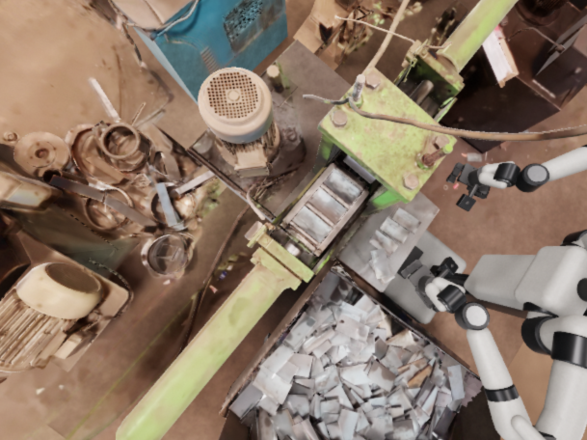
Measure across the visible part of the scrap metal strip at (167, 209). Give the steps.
Physical size ≈ 26.1 cm
Endpoints: (159, 183), (173, 225)
Size in pixels = √((173 − 159)² + (225 − 183)²) = 44 px
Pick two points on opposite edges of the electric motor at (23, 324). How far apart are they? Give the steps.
Physical size ≈ 24.2 cm
Endpoints: (0, 301), (56, 356)
Size in pixels = √((56 − 0)² + (356 − 301)²) = 78 px
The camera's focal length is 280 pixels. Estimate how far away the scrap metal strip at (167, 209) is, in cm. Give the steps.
Distance = focal length × physical size / size in pixels = 280 × 26.1 / 44 = 166.1 cm
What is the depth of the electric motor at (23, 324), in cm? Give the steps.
Distance = focal length × physical size / size in pixels = 280 × 24.2 / 78 = 86.9 cm
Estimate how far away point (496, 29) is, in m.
1.40
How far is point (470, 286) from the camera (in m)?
1.05
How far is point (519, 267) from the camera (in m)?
0.90
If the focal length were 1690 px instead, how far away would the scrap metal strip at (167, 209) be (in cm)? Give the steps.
Distance = focal length × physical size / size in pixels = 1690 × 26.1 / 44 = 1002.5 cm
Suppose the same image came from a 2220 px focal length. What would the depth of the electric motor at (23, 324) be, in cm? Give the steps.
Distance = focal length × physical size / size in pixels = 2220 × 24.2 / 78 = 688.8 cm
